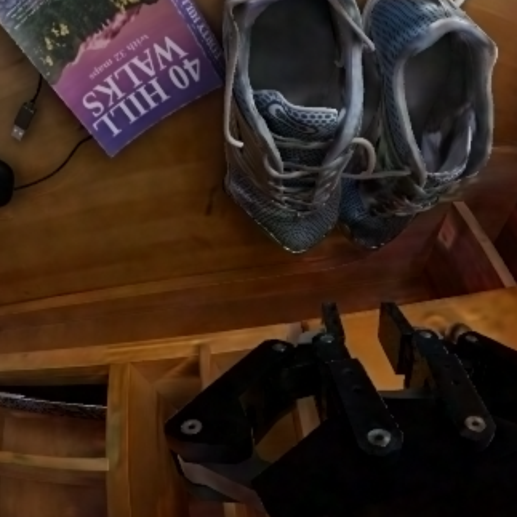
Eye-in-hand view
How much up-down offset separates the grey sneaker at (295, 119) from the TCP's approach line in the tool frame in centimeters? Round it. Leave out the unit. Use signs: + is down.

-10

How far does the arm still need to advance before the fingertips are even with the purple paperback book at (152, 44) in centimeters? Round it. Leave out the unit.

6

To center the purple paperback book on the gripper's axis, what sideways and vertical motion is required in centimeters? Round it. Leave out the unit. Use signs: + is left and down.

[13, -17]

Distance the end effector must still advance to come level with the grey sneaker at (295, 119) in centimeters? Round it. Leave out the unit.

2

Give the two-axis move, ignoring depth, that centers the gripper on the surface at (434, 72). (in centimeters) Round it. Leave out the unit. Positive means left and down.

[-8, -16]

Would moving the gripper 17 centimeters in its pointing direction leave it still before the surface at (434, 72)? Write 1 for yes and 0 for no.

0

Determine whether the surface at (280, 292) is within 20 centimeters of the end-effector fingertips. Write 1 for yes and 0 for no.

0

